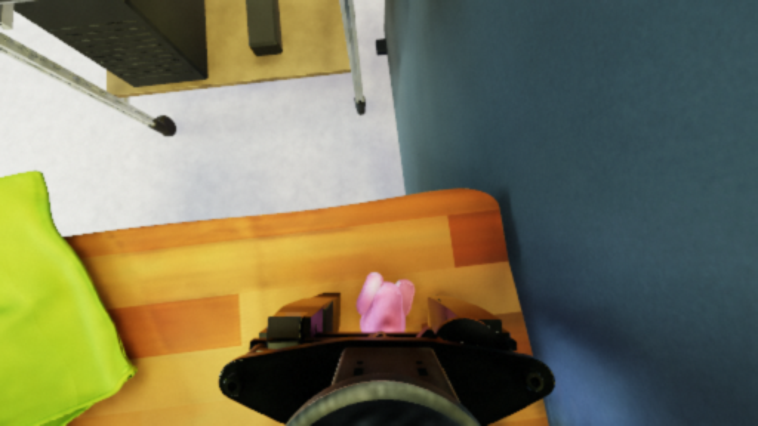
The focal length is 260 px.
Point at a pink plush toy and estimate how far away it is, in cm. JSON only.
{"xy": [384, 315], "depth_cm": 13.5}
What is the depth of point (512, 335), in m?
0.154
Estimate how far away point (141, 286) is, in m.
0.158
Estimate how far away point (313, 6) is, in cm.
57.7
